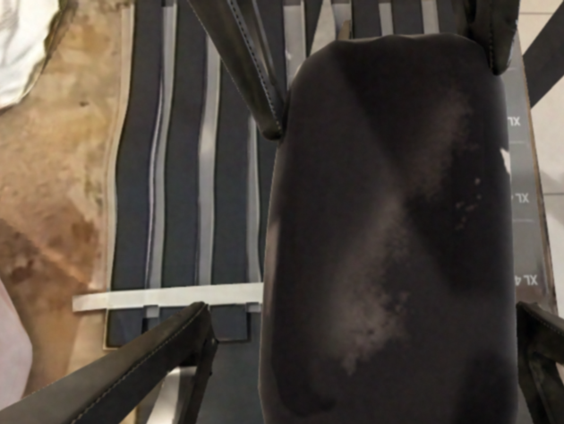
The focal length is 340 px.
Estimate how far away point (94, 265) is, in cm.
25.4
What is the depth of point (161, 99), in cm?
26.9
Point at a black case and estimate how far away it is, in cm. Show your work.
Location: (371, 126)
Endpoints: (264, 263), (513, 257)
Span in the image = sqrt((513 - 264)^2 + (263 - 257)^2) = 249 px
Real span: about 5.9 cm
Distance from the camera = focal length * real span / span in the image = 340 * 5.9 / 249 = 8.1 cm
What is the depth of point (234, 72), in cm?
8.2
